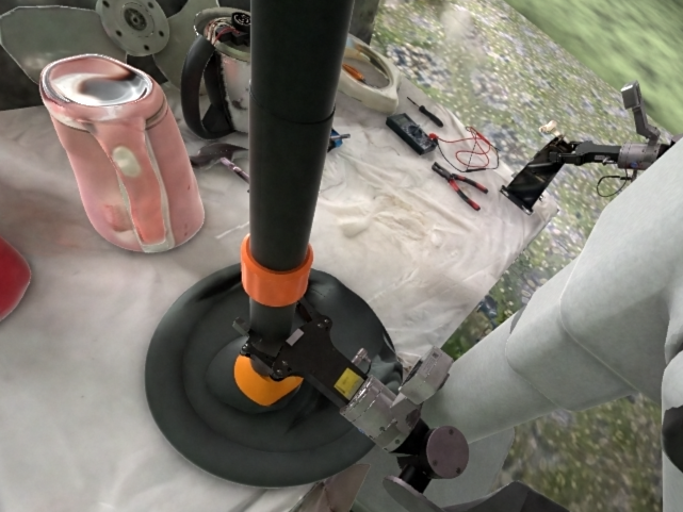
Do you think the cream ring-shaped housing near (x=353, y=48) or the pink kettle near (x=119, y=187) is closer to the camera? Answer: That would be the pink kettle.
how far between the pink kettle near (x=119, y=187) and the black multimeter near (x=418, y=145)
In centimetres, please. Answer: ~68.9 cm
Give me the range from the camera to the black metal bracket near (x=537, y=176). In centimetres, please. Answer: Roughly 92.6 cm from the viewpoint.
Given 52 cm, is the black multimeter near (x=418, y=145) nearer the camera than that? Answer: No
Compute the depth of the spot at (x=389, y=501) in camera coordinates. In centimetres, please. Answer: Maybe 91.8 cm.
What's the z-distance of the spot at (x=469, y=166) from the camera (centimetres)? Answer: Depth: 108.9 cm.
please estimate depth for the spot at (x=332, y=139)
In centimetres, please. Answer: Roughly 93.0 cm from the viewpoint.
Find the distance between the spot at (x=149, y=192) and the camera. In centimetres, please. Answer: About 58.9 cm from the camera.
